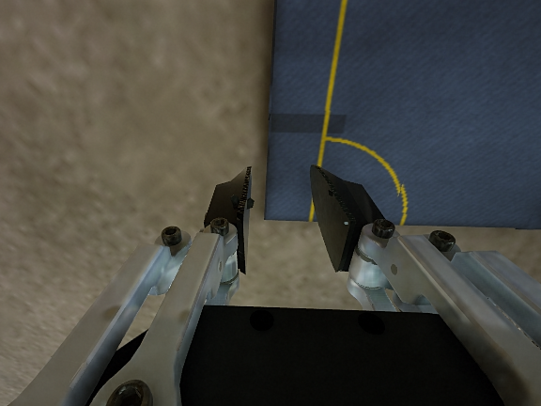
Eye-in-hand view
[request] How far across, left or right, is pixel x=101, y=77 from the jaws? Answer in a sentence.
[reply] Seen from the wrist camera, pixel x=101, y=77 is offset from the fingertips by 99 mm left.
